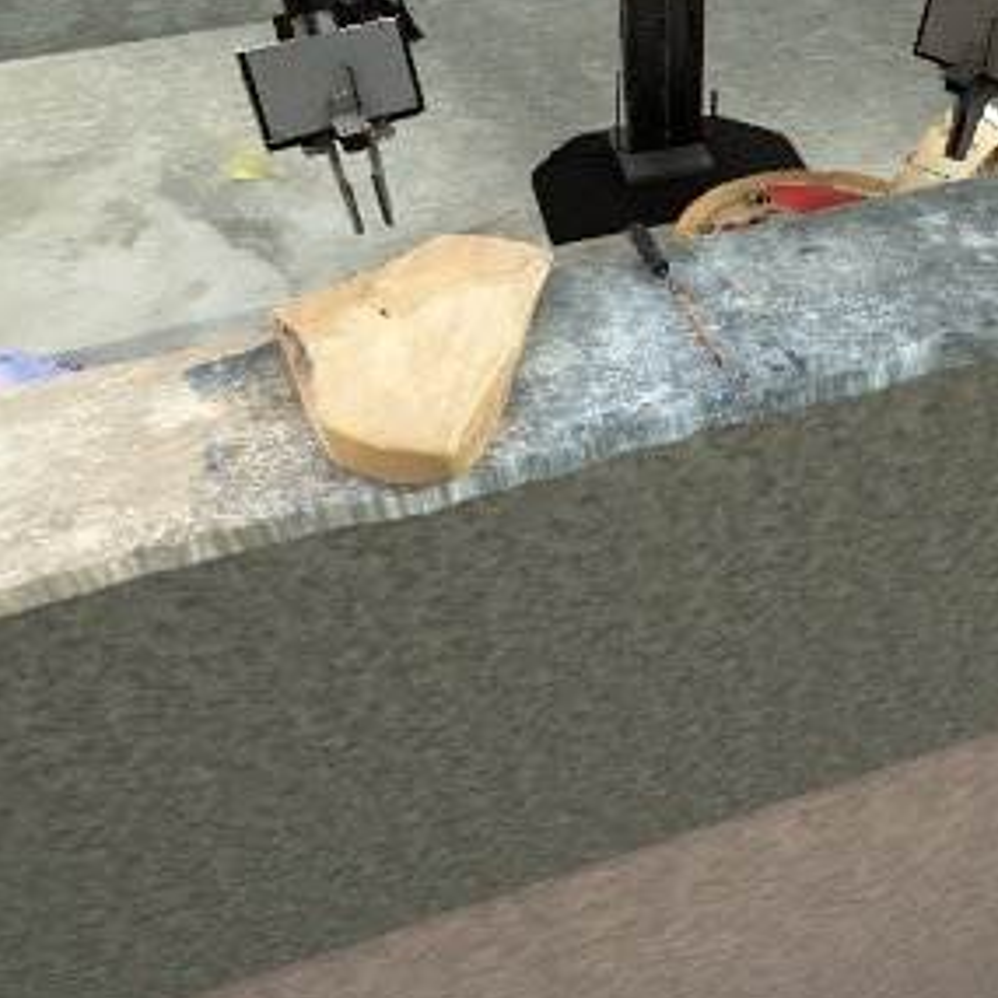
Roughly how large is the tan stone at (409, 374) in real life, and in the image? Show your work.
Real size ≈ 22.5 cm
Edges: (308, 417), (534, 321)
Size in pixels = sqrt((534 - 308)^2 + (417 - 321)^2) = 246 px
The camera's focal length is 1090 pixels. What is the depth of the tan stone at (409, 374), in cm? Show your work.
Distance = focal length * real size / size in pixels = 1090 * 22.5 / 246 = 99.7 cm
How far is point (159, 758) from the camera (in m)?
1.089
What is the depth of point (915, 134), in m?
2.770
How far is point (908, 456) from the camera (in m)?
1.147
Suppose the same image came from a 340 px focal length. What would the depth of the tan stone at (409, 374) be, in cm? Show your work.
Distance = focal length * real size / size in pixels = 340 * 22.5 / 246 = 31.1 cm
